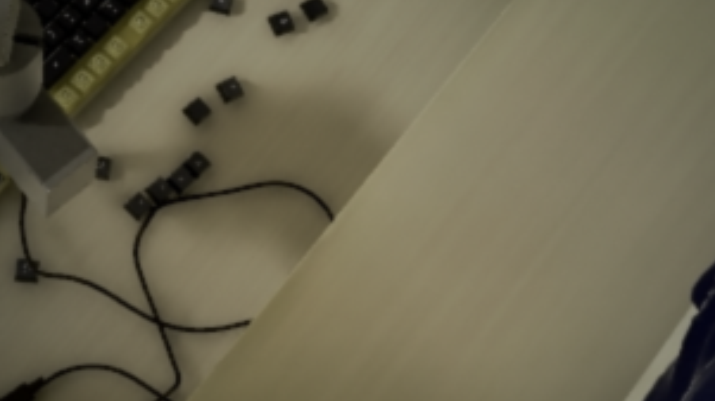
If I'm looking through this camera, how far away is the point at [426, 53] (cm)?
Roughly 138.7 cm
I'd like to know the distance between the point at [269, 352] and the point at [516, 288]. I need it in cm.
Roughly 16.5 cm
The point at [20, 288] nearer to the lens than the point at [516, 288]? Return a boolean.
False
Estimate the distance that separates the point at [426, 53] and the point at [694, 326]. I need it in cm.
Roughly 57.2 cm
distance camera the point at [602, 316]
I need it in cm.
Roughly 109.5 cm
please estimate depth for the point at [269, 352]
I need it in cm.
Roughly 104.8 cm
